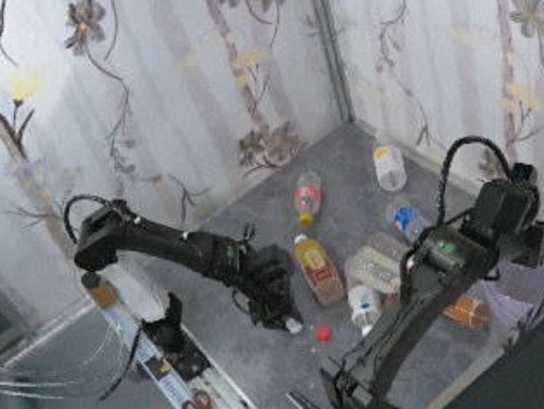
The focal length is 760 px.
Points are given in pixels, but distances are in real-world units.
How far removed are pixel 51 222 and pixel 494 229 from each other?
107.8cm

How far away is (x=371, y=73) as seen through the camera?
193.5cm

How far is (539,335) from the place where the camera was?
0.448 metres

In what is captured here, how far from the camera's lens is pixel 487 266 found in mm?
1028

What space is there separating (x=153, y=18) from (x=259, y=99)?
1.278 feet

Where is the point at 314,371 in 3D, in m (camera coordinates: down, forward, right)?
(0.347, 1.567, 0.088)

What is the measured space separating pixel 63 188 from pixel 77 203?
0.058 meters

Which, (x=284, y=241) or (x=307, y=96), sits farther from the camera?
(x=307, y=96)

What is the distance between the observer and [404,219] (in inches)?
67.77

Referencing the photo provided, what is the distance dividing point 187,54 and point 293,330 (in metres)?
0.673

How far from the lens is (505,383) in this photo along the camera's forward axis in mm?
452

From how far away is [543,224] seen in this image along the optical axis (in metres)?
1.138

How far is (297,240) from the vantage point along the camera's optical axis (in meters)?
1.783

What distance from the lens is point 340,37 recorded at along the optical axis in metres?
1.938

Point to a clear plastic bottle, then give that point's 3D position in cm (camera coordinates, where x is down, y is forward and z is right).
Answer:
(373, 260), at (11.7, 157.9, 21.1)

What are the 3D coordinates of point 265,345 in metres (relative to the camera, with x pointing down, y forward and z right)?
(0.307, 1.644, -0.013)

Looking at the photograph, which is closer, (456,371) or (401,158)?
(456,371)
